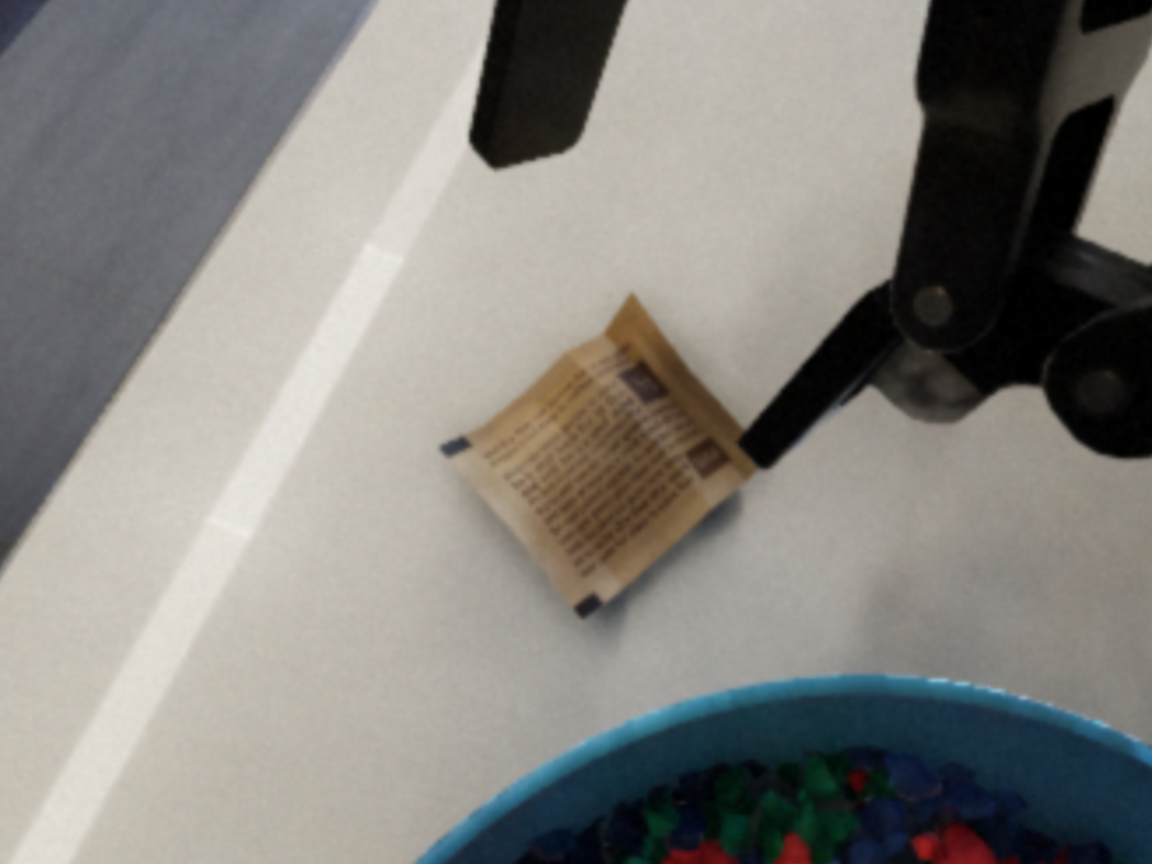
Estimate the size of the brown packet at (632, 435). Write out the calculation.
Actual size ≈ 5.5 cm
Opposite edges: (514, 532), (700, 381)
Size in pixels = √((700 - 514)² + (532 - 381)²) = 240 px
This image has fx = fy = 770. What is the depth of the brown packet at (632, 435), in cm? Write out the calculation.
Distance = focal length · actual size / size in pixels = 770 · 5.5 / 240 = 17.6 cm
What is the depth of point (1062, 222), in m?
0.092
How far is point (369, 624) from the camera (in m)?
0.169
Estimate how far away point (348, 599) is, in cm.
17.1
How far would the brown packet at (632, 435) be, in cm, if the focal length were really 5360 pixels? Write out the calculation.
Distance = focal length · actual size / size in pixels = 5360 · 5.5 / 240 = 122.8 cm
